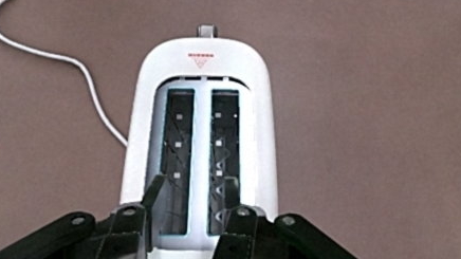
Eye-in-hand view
Operator: Using the camera on my hand, how far up or down is the toaster cord at [92, 87] from where I point? Roughly is fine.
Robot: 4 cm up
Operator: Using the camera on my hand, how far up or down is pixel [113, 58] from where I point? Roughly is fine.
Robot: 8 cm up
Operator: Is the toaster cord at [92, 87] right of the gripper or left of it?
Robot: left
Operator: Say whether the arm needs to shift left or right to align with pixel [182, 146].
Robot: left
